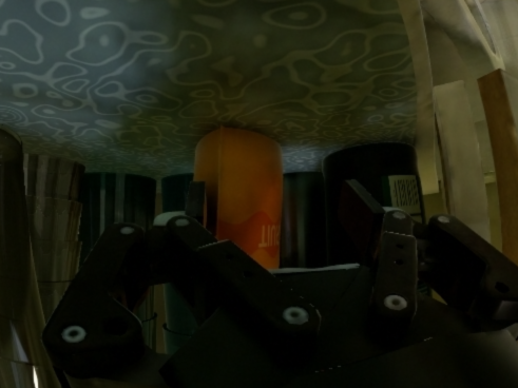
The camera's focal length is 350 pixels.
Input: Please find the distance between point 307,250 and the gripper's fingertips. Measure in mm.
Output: 122 millimeters
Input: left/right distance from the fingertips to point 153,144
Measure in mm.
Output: Left: 62 millimeters
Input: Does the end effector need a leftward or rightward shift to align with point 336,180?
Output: Right
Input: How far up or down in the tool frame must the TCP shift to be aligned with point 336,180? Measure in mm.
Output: Down: 10 millimeters
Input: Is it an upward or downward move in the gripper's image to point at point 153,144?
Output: Up
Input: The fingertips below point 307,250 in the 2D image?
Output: No
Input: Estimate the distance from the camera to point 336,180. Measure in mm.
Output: 215 millimeters
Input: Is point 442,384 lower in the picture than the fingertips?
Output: Yes
